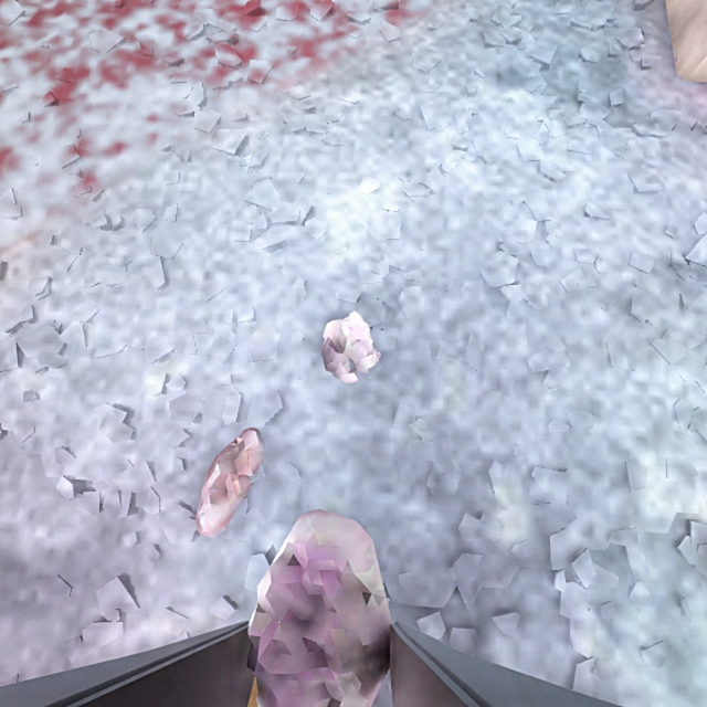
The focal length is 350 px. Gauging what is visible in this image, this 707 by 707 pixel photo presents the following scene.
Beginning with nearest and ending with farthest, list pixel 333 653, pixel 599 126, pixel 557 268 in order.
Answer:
pixel 333 653
pixel 557 268
pixel 599 126

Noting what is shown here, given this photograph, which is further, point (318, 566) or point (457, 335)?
point (457, 335)

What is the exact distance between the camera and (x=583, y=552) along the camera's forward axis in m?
0.125

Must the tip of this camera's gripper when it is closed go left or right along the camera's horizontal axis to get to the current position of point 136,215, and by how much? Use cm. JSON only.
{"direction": "left", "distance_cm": 8.6}

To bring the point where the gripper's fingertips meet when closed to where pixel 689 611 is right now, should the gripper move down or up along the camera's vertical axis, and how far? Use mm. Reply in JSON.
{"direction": "down", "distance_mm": 26}

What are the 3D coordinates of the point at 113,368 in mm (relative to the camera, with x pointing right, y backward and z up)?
(-97, -142, -6)

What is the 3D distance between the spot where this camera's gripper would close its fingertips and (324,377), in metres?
0.082

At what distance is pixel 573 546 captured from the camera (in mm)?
128

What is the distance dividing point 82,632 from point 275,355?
0.117 meters

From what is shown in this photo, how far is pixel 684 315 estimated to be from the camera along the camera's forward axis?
0.479 feet

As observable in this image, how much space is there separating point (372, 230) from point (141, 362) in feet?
0.361

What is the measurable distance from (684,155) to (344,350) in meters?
0.186

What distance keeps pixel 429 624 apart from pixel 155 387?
0.435 ft

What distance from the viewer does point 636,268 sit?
0.486 ft

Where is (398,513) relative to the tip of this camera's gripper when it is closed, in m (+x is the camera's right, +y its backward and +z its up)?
(0.024, -0.050, 0.006)

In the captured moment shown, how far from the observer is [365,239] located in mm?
151

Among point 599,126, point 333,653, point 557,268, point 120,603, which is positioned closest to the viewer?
point 333,653

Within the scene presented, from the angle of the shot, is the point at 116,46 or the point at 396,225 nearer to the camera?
the point at 396,225

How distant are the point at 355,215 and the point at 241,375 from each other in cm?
8.3

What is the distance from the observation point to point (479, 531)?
127 millimetres

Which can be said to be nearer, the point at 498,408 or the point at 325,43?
the point at 498,408

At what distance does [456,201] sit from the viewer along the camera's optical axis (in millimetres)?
157

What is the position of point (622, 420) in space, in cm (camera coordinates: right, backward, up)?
(10.4, -13.7, -2.6)

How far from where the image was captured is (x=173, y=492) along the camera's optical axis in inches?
5.24

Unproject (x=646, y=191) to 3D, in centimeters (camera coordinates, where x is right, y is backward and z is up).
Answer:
(13.1, -15.7, 7.2)

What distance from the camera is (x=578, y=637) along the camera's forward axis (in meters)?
0.123
